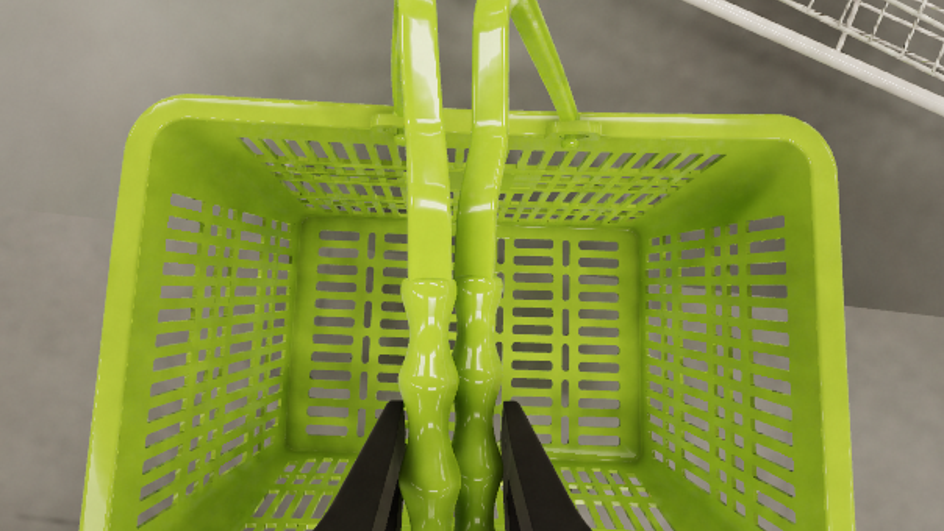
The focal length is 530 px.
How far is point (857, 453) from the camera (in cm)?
48.7
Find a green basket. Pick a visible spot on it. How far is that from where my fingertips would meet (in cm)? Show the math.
Where the fingertips would meet: pixel (453, 417), depth ≈ 11.7 cm
Green basket: pixel (160, 164), depth ≈ 26.5 cm
Ahead = object depth - fingertip depth = 26.5 - 11.7 = 14.8 cm
Right of the fingertips ≈ -14.8 cm
Down from the fingertips ≈ -7.0 cm
Straight-line distance = √(ahead² + right² + down²) = √(14.8² + (-14.8)² + (-7.0)²) = 22.1 cm
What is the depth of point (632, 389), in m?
0.42
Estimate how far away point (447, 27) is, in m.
0.54
